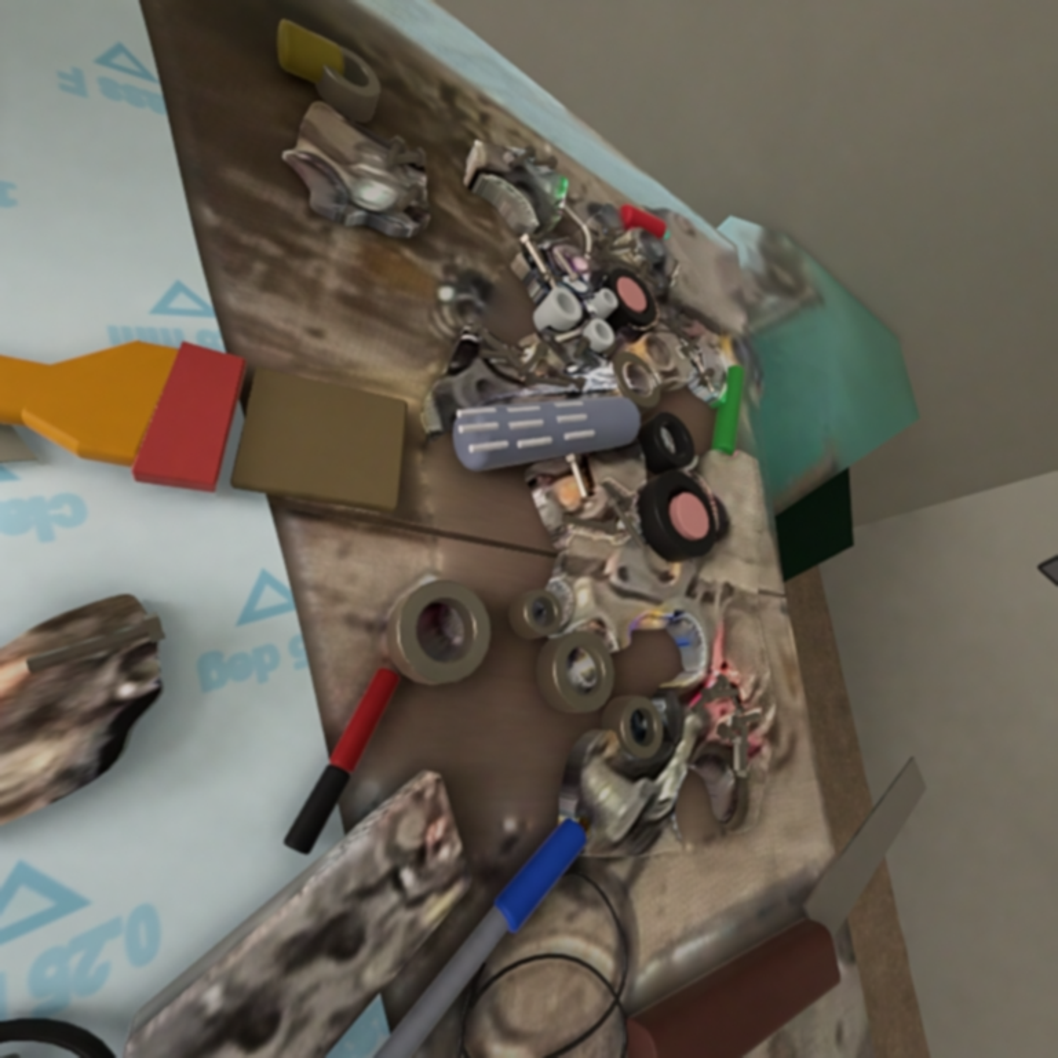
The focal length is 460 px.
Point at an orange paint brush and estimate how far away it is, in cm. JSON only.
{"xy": [132, 404], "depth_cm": 14.1}
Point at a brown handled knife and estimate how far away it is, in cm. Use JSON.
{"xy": [725, 996], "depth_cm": 18.9}
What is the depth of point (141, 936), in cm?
11.8
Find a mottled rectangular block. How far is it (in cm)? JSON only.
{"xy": [331, 941], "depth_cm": 12.6}
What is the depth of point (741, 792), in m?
0.241
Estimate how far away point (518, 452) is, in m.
0.210
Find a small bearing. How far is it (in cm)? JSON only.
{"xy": [639, 718], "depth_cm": 21.8}
